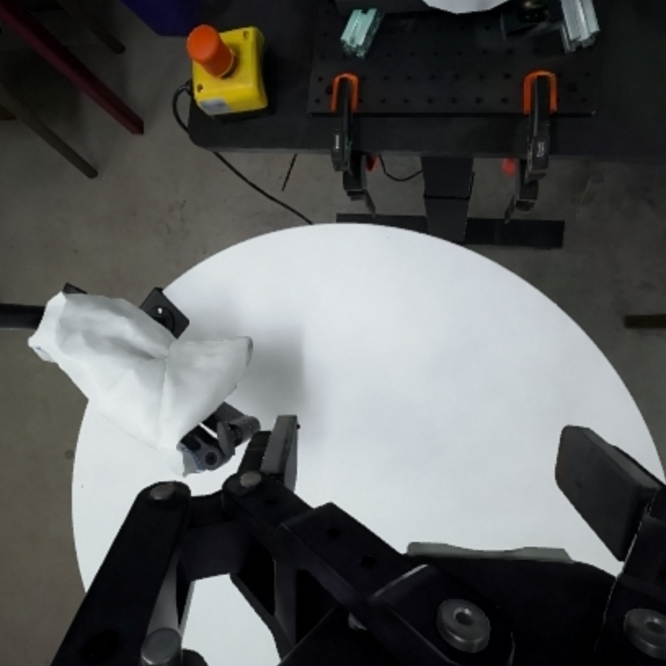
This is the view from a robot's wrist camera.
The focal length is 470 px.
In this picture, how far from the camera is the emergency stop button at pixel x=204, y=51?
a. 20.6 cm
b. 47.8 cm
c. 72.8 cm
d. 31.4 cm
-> b
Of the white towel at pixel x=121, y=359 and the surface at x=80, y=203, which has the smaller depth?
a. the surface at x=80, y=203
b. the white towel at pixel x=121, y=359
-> b
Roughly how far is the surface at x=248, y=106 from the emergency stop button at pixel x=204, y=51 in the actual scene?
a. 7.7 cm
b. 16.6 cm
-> a
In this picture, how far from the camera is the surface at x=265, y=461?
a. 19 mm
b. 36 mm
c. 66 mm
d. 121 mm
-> d
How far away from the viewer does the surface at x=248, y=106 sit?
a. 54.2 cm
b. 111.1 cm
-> a
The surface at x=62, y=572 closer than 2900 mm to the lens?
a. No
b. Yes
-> b
